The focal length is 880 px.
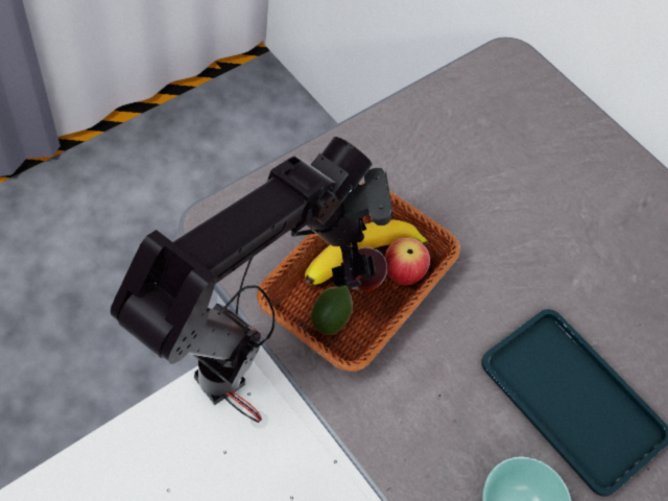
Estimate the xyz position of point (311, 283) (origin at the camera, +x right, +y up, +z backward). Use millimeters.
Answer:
(-34, -50, -1339)

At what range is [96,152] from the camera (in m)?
2.385

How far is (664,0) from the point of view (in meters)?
1.431

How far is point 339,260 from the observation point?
4.451 ft

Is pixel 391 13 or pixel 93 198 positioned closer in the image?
pixel 391 13

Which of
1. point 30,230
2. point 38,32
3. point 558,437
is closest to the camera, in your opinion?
point 558,437

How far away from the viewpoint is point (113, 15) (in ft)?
7.057

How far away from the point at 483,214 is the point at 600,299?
23.2 centimetres

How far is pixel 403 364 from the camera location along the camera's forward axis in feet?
4.343

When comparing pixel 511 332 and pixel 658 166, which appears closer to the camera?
pixel 511 332

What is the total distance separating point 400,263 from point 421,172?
0.801 feet

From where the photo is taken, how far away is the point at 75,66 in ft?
7.132

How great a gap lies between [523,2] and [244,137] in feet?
3.289

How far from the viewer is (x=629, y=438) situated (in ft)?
4.261

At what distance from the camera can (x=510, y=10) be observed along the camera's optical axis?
5.667 ft

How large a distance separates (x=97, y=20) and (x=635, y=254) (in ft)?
4.532

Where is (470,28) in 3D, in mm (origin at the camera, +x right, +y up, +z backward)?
(286, 465, -1852)
